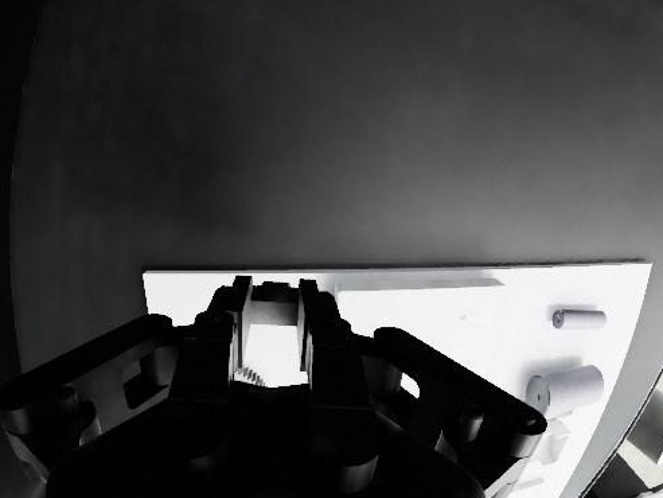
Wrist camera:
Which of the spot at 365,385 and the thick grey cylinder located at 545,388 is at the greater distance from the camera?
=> The thick grey cylinder located at 545,388
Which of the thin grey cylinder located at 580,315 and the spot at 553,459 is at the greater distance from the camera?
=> The spot at 553,459
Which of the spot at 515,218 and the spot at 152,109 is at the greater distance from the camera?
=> The spot at 515,218
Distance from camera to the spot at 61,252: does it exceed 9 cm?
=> Yes
